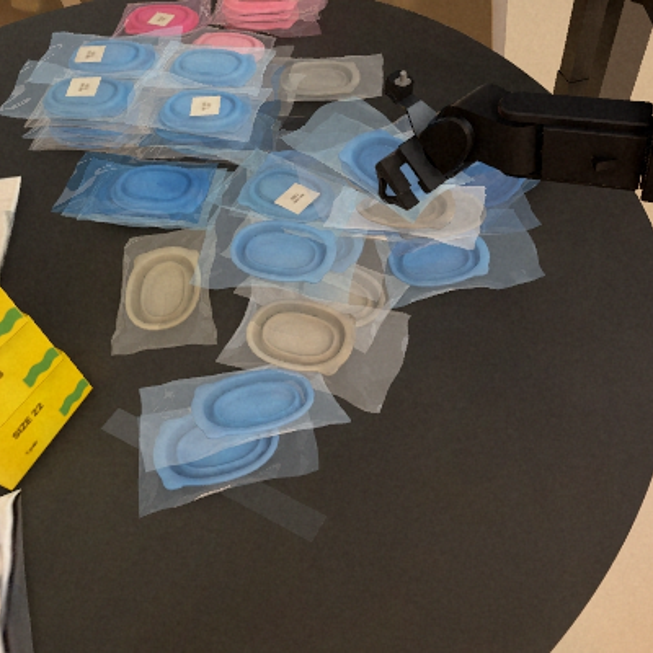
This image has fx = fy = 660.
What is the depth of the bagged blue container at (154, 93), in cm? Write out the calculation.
Real span ≈ 19.9 cm
Edges: (129, 95), (256, 116)
Span in pixels = √((256 − 129)² + (116 − 95)²) = 129 px
Depth = focal length × real span ÷ span in pixels = 660 × 19.9 ÷ 129 = 101.8 cm
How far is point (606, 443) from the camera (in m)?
0.766
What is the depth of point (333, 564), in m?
0.689
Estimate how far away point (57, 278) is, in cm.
90.9
